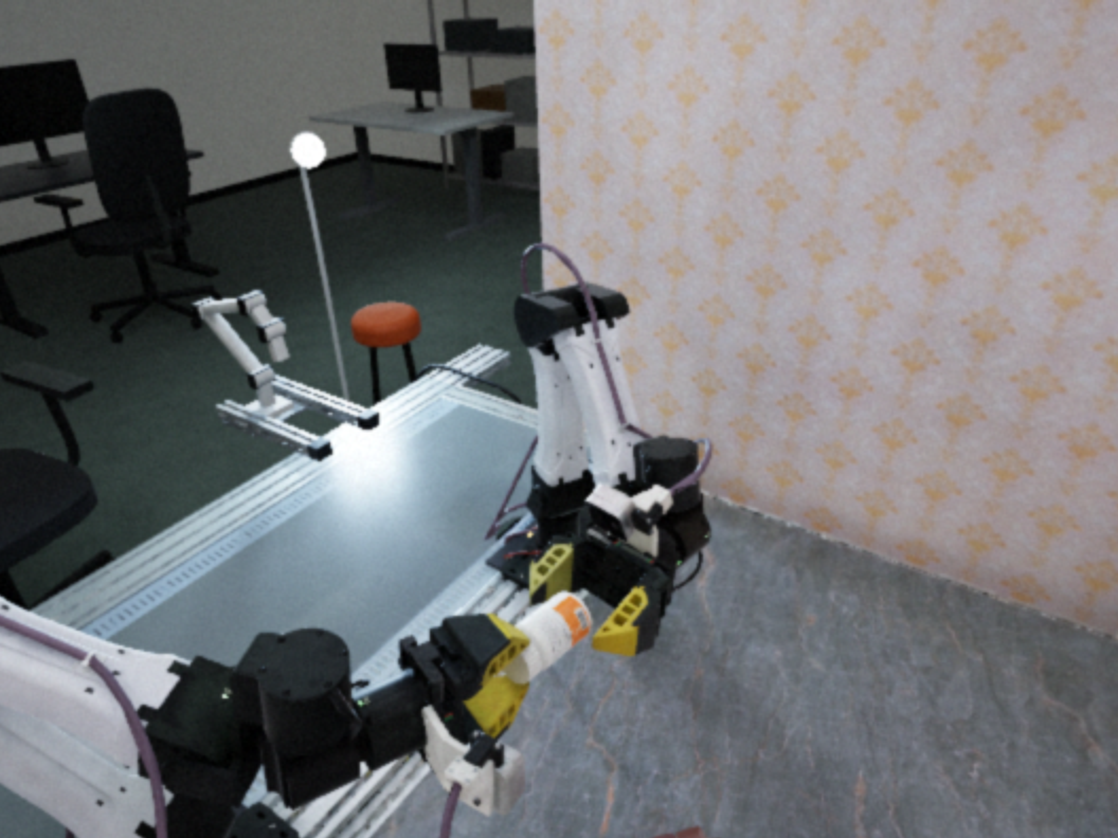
depth reading for the white pill bottle @ (x=574, y=621) = 64.2 cm.
the white pill bottle @ (x=574, y=621)_width = 4.3 cm.
